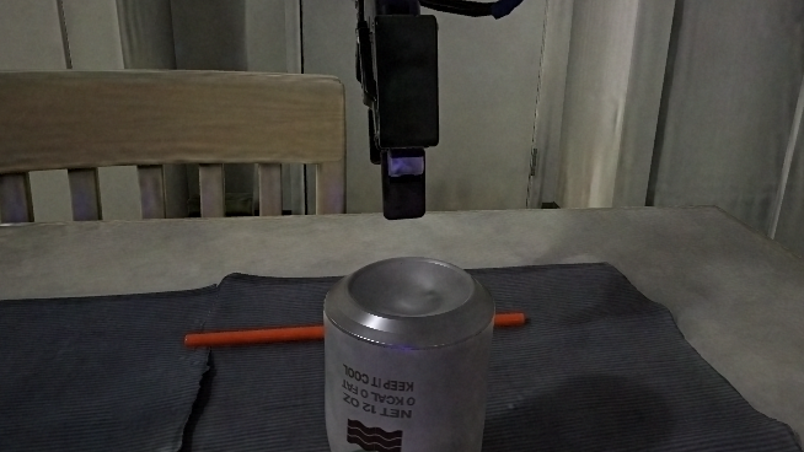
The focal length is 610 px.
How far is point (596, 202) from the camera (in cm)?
221.3
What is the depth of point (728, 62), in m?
2.076
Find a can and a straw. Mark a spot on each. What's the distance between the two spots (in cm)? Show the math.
Can: pixel (407, 307), depth ≈ 23.8 cm
Straw: pixel (301, 332), depth ≈ 41.0 cm
Gap in the image plane ≈ 9.9 cm
Depth gap = 41.0 - 23.8 = 17.2 cm
Distance = √(gap in the image plane² + depth gap²) = √(9.9² + 17.2²) = 19.8 cm
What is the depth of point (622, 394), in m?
0.379
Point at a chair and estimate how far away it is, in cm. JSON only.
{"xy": [143, 107], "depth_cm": 64.3}
